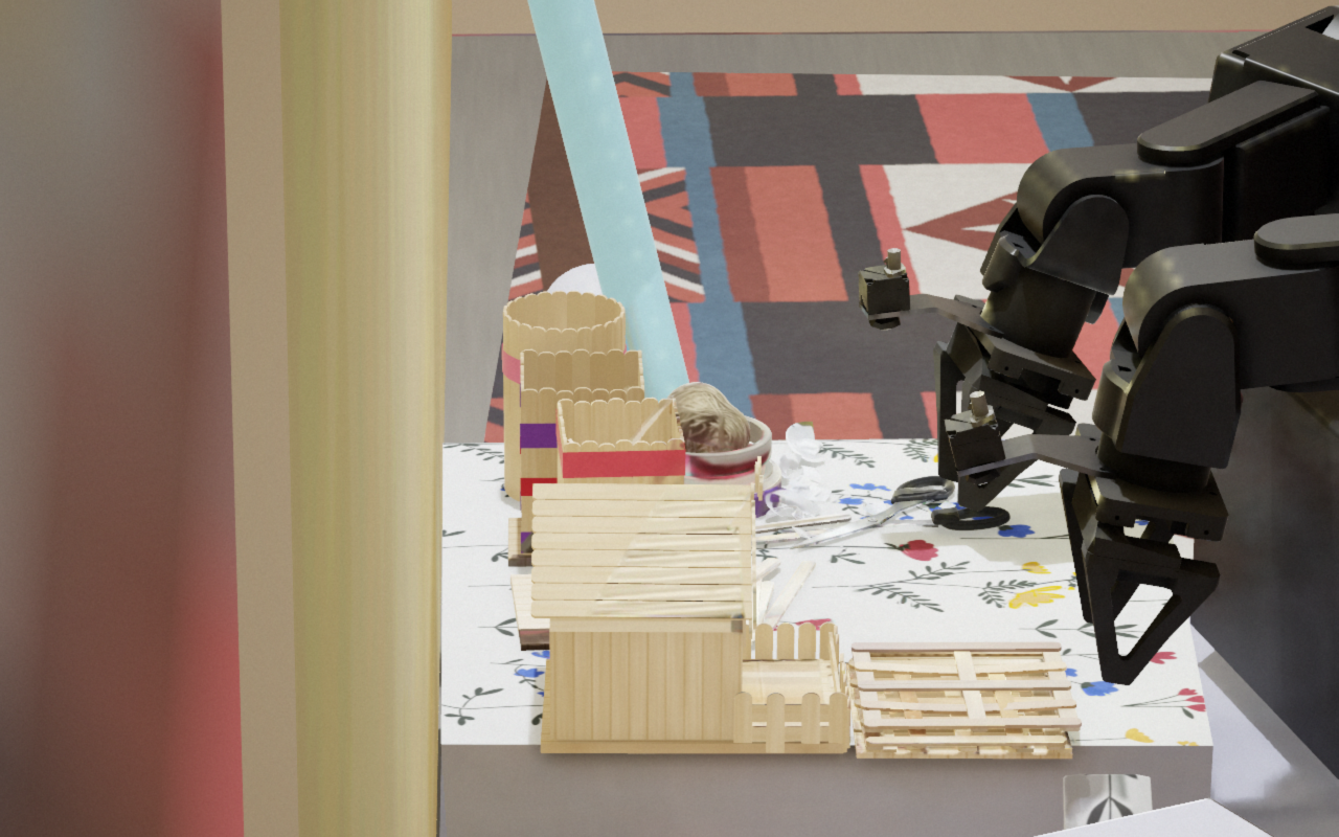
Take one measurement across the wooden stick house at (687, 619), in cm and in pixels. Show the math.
Actual size ≈ 14.1 cm
Edge pixels: (677, 484), (697, 753)
Size in pixels = sqrt((697 - 677)^2 + (753 - 484)^2) = 270 px
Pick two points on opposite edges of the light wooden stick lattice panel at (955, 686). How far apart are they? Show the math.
Actual size ≈ 11.3 cm
Edge pixels: (857, 687), (1071, 686)
Size in pixels = sqrt((1071 - 857)^2 + (687 - 686)^2) = 214 px
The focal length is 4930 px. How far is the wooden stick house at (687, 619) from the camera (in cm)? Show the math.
Distance from the camera = focal length * actual size / size in pixels = 4930 * 14.1 / 270 = 257.5 cm
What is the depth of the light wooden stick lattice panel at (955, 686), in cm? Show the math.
Distance from the camera = focal length * actual size / size in pixels = 4930 * 11.3 / 214 = 260.3 cm
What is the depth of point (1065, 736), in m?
2.58
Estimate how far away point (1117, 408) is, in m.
2.42
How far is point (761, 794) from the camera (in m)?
2.60
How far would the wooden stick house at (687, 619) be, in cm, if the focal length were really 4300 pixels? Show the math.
Distance from the camera = focal length * actual size / size in pixels = 4300 * 14.1 / 270 = 224.6 cm
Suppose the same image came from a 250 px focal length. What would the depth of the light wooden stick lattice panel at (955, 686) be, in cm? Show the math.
Distance from the camera = focal length * actual size / size in pixels = 250 * 11.3 / 214 = 13.2 cm
